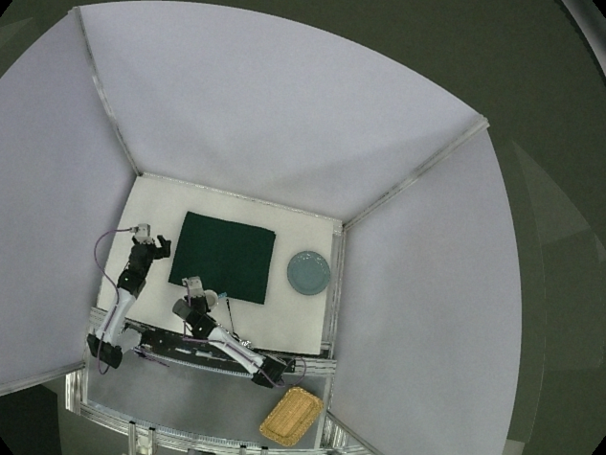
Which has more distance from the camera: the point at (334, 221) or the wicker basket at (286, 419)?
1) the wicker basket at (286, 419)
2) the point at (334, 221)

2) the point at (334, 221)

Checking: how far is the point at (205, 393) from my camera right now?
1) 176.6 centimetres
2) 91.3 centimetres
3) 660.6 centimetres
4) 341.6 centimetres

2) 91.3 centimetres

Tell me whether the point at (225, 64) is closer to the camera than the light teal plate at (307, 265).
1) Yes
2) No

1) Yes

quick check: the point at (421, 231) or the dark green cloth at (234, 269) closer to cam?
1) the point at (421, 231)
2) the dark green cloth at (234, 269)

1) the point at (421, 231)

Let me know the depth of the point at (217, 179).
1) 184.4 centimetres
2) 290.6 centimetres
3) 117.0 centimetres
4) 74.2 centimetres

3) 117.0 centimetres

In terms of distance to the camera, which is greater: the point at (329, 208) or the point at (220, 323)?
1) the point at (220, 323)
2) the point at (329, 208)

2) the point at (329, 208)

